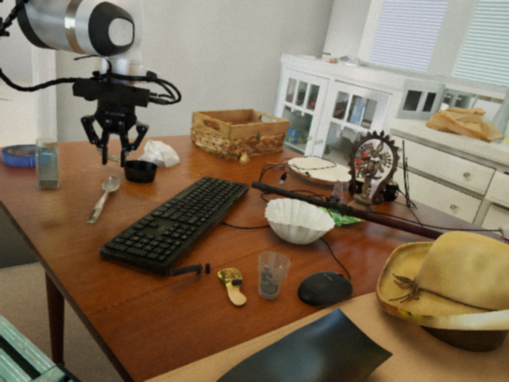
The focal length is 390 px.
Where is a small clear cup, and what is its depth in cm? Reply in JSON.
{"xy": [273, 280], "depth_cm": 60.1}
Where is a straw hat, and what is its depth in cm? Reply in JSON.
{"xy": [468, 294], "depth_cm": 56.3}
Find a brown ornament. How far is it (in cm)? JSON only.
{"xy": [360, 204], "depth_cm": 100.0}
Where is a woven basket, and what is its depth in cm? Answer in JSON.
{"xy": [235, 142], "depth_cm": 125.6}
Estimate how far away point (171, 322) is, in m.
0.539
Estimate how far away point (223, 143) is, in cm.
124.6
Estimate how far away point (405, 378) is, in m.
0.512
